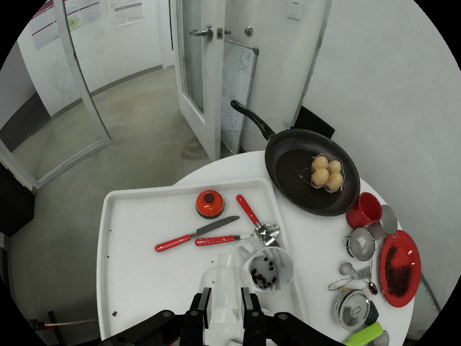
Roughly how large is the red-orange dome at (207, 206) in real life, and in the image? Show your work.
True size ≈ 6.8 cm
Edge pixels: (199, 215), (220, 194)
Size in pixels = √((220 - 199)² + (215 - 194)²) = 30 px
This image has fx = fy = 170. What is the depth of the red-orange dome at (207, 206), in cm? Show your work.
Depth = focal length × true size / size in pixels = 170 × 6.8 / 30 = 38.5 cm
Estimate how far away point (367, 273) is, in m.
0.309
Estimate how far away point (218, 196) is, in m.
0.395
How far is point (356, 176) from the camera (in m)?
0.441
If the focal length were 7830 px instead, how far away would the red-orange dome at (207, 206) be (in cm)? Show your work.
Depth = focal length × true size / size in pixels = 7830 × 6.8 / 30 = 1774.8 cm
